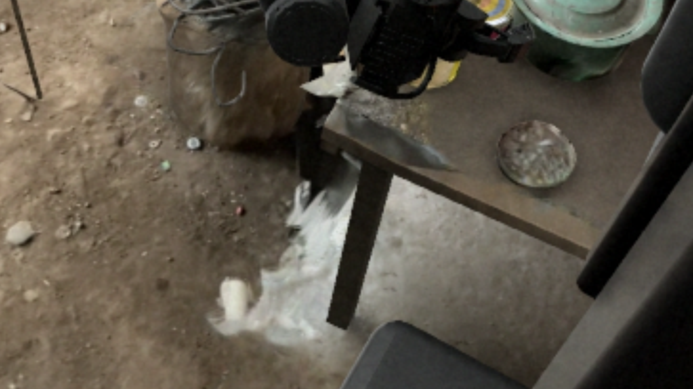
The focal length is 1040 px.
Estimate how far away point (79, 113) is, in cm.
210.7
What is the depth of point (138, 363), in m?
1.823
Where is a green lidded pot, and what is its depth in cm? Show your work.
Location: (600, 61)
Opposite edges: (514, 5), (662, 5)
Size in the image = 662 - 514 = 148 px
Actual size ~ 20.0 cm
Depth = focal length * actual size / size in the image = 1040 * 20.0 / 148 = 140.5 cm
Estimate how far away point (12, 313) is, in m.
1.852
